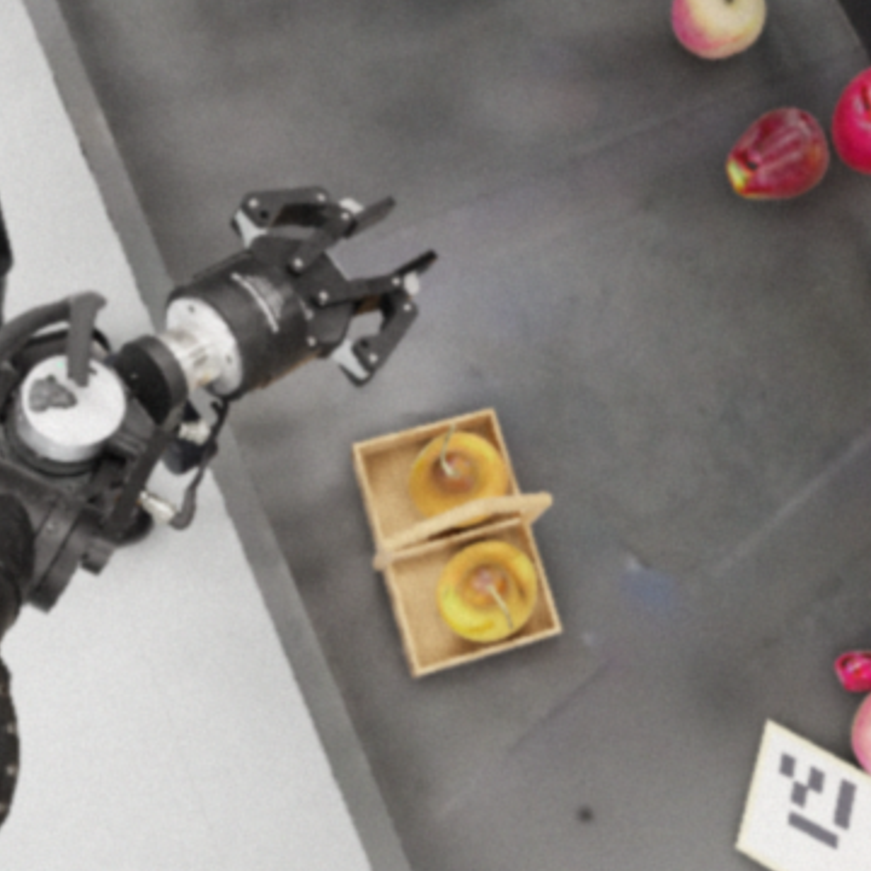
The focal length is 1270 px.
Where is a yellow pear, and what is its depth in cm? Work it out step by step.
Location: (477, 596)
Opposite edges: (436, 591), (537, 591)
Span in the image = 537 - 436 = 101 px
Real span ≈ 7.6 cm
Depth = focal length × real span / span in the image = 1270 × 7.6 / 101 = 95.6 cm
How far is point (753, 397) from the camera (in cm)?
108.5
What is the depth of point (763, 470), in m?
1.07
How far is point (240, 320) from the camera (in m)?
0.71
